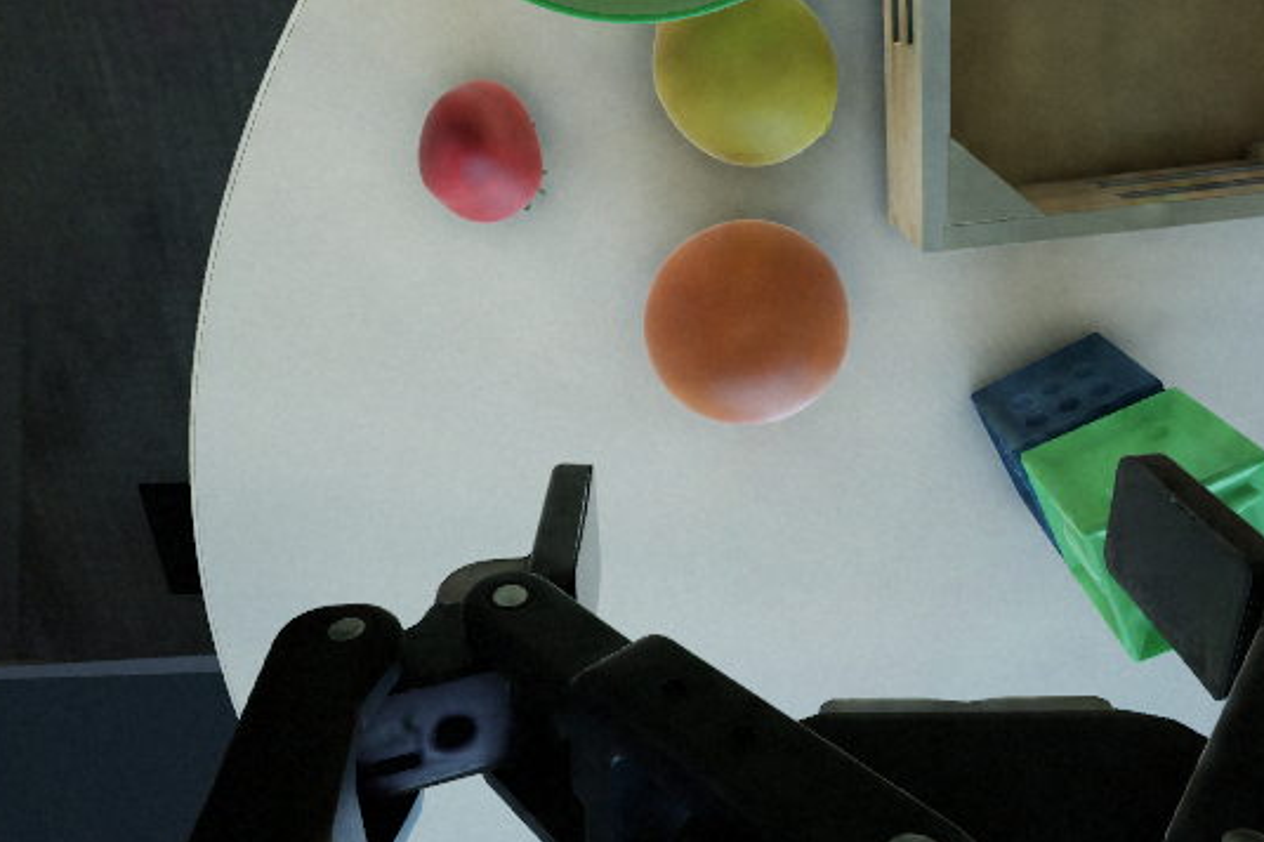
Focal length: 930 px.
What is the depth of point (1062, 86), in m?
0.32
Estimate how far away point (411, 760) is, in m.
0.11
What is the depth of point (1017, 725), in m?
0.09
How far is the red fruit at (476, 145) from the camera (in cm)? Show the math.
Real size: about 4.5 cm
Edges: (458, 84), (499, 221)
Size in pixels = sqrt((499 - 458)^2 + (221 - 84)^2) = 143 px
Depth = focal length * real size / size in pixels = 930 * 4.5 / 143 = 29.3 cm
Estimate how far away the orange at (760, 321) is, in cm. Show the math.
Real size: about 6.9 cm
Edges: (643, 321), (850, 321)
Size in pixels = 850 - 643 = 207 px
Depth = focal length * real size / size in pixels = 930 * 6.9 / 207 = 31.0 cm
